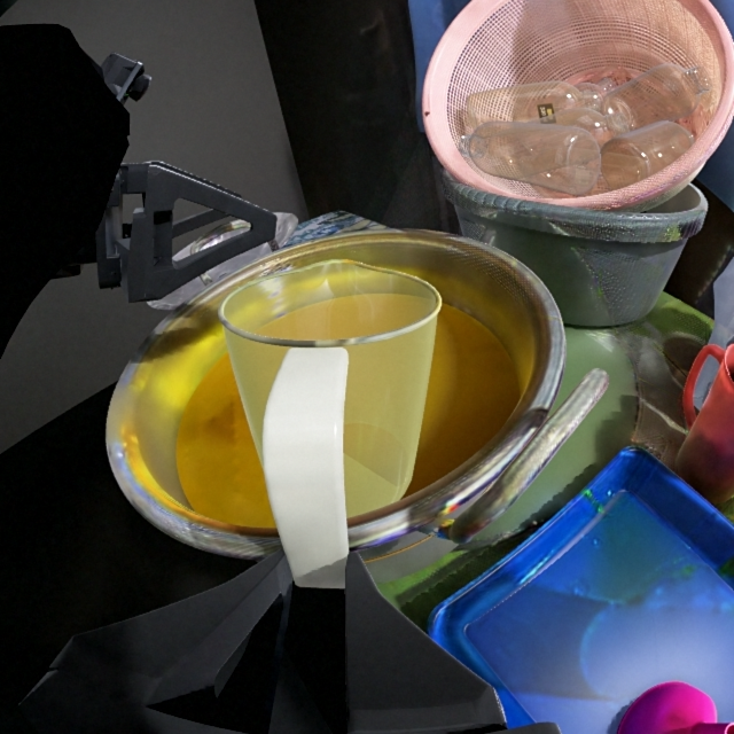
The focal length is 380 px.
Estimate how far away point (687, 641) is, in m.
0.13
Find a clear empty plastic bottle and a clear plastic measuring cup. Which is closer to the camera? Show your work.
Clear empty plastic bottle: pixel (541, 146), depth ≈ 25.4 cm
Clear plastic measuring cup: pixel (340, 444), depth ≈ 8.5 cm
Comparison: 8.5 < 25.4
Closer: clear plastic measuring cup
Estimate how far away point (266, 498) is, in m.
0.20
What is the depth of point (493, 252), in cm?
24.4
